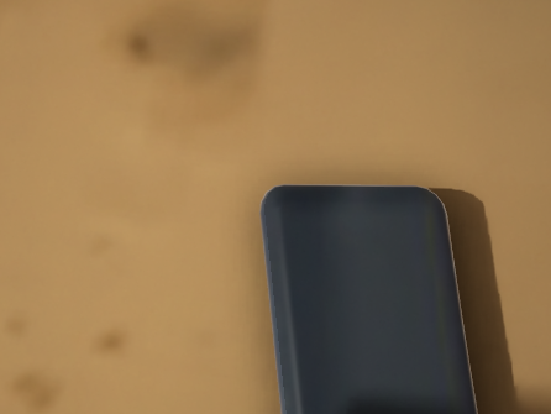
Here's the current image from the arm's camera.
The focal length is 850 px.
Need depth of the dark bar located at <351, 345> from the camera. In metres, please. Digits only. 0.156
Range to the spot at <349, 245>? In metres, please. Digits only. 0.160
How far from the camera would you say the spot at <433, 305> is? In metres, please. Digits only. 0.157
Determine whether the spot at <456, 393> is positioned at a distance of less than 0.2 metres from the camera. yep
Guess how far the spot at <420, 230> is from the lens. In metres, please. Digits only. 0.160
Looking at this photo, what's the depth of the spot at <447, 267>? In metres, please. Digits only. 0.159
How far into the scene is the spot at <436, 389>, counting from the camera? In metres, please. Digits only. 0.153
